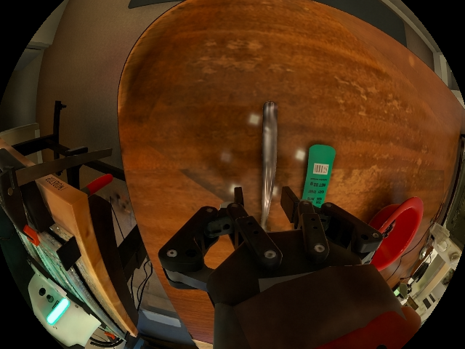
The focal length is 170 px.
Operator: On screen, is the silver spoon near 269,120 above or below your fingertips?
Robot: above
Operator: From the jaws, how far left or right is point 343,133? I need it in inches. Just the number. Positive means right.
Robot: 3.7
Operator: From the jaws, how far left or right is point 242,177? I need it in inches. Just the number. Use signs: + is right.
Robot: -0.8
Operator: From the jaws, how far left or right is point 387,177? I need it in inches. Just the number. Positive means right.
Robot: 7.8
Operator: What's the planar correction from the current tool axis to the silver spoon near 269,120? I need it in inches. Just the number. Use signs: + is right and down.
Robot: [0.2, -2.9]
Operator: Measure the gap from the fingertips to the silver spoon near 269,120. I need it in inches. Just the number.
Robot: 3.0
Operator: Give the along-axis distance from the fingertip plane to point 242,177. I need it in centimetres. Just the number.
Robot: 1.1
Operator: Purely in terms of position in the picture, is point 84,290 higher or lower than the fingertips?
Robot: lower
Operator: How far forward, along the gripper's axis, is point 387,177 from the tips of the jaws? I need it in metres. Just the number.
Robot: 0.005
